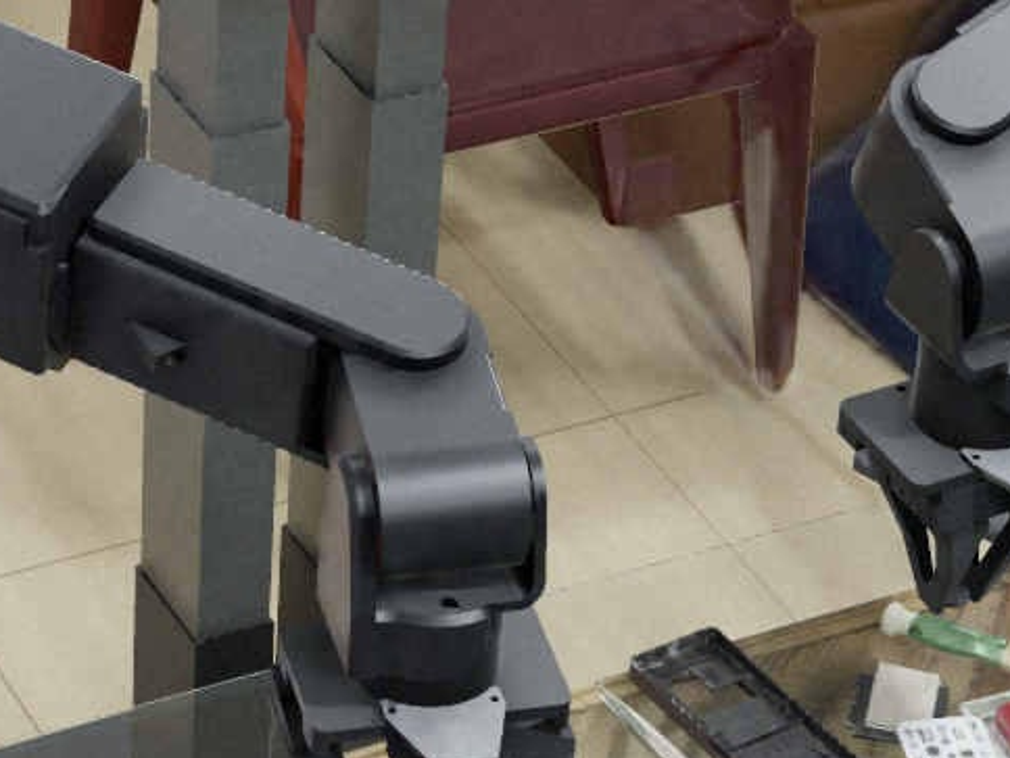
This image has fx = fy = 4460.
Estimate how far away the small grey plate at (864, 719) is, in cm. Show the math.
True size: about 4.2 cm
Opposite edges: (853, 696), (947, 715)
Apparent size = sqrt((947 - 853)^2 + (715 - 696)^2) = 96 px
Depth = focal length * true size / apparent size = 4460 * 4.2 / 96 = 195.1 cm
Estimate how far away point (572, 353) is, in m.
3.799
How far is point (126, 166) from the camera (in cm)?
171.3
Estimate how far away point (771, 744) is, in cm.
194.4
